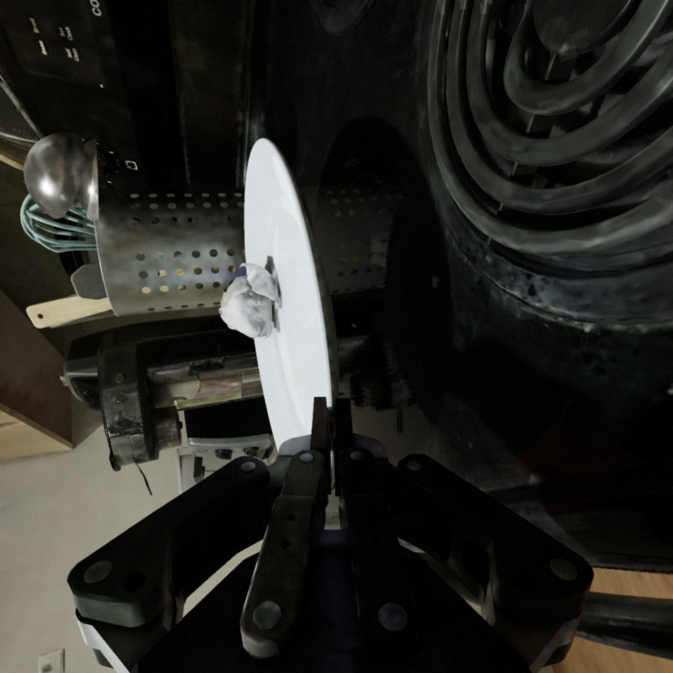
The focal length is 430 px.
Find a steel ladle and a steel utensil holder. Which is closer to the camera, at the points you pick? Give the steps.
Steel ladle: at (48, 158), depth ≈ 29.1 cm
Steel utensil holder: at (116, 216), depth ≈ 35.8 cm
Depths: 29.1 < 35.8
Answer: steel ladle
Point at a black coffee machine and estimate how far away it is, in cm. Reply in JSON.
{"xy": [134, 430], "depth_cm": 64.2}
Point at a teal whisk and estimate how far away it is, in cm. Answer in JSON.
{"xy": [33, 222], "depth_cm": 35.0}
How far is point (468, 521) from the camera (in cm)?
11.9
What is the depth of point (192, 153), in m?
0.654
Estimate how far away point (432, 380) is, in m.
0.229
